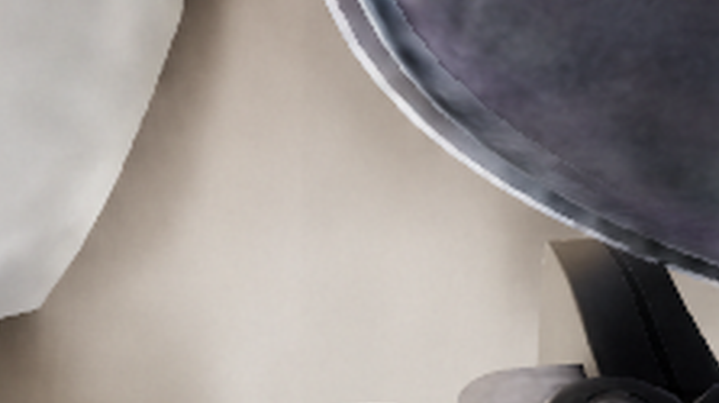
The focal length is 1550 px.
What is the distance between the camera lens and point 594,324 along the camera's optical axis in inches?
5.58

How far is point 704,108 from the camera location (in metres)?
0.130

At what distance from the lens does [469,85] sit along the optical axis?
5.24 inches

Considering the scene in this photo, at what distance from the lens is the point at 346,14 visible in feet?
0.451

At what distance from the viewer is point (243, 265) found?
0.591 ft

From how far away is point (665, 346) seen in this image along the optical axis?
5.51 inches

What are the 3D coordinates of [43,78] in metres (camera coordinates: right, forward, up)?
(-0.031, 0.154, 0.012)

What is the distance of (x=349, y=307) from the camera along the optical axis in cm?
18.2

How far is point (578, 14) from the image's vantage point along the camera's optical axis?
0.411ft

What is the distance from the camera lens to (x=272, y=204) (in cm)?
17.7

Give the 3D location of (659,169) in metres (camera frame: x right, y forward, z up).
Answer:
(0.027, 0.136, 0.003)

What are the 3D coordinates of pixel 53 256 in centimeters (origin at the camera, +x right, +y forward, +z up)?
(-3.2, 16.1, -0.6)
